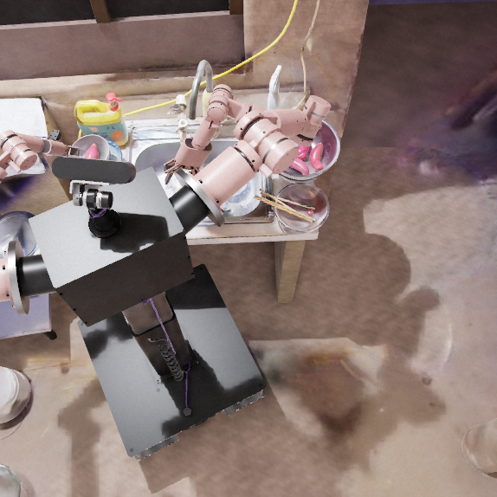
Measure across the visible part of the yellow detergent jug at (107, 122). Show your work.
True size: about 18.3 cm
Opposite edges: (74, 114), (126, 127)
Size in pixels = sqrt((126 - 74)^2 + (127 - 114)^2) = 54 px
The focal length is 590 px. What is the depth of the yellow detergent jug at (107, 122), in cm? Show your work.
Distance = focal length * true size / size in pixels = 590 * 18.3 / 54 = 199.9 cm
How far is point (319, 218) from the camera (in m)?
1.938
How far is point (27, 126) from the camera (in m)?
2.008
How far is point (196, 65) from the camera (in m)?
2.021
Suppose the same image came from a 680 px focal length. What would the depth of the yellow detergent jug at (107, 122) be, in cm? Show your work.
Distance = focal length * true size / size in pixels = 680 * 18.3 / 54 = 230.4 cm
